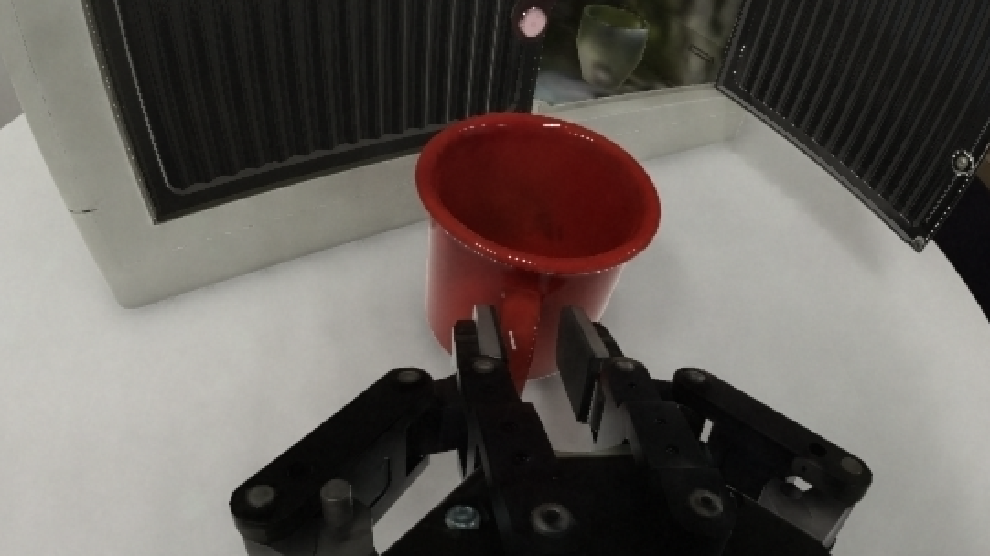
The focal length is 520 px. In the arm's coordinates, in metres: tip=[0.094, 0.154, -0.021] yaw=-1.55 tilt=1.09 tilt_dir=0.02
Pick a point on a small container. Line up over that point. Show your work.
Small container: at (602, 55)
Where the gripper would land: (506, 387)
Error right in the picture ≈ 0.101 m
Error up in the picture ≈ 0.272 m
Picture right, in the arm's axes = (cos(yaw), sin(yaw)) = (cos(-1.55), sin(-1.55)) = (0.021, -1.000)
Picture up, in the arm's axes = (-sin(yaw), cos(yaw)) = (1.000, 0.021)
Move = error right × picture right + error up × picture up = 0.101 × (0.021, -1.000) + 0.272 × (1.000, 0.021) = (0.274, -0.095) m
New position = tip + move = (0.094, 0.154) + (0.274, -0.095) = (0.368, 0.059) m
Distance to move = √(0.274² + (-0.095)²) = 0.290 m
Lined up already (within 0.02 m)? 0.290 ≥ 0.02, so no
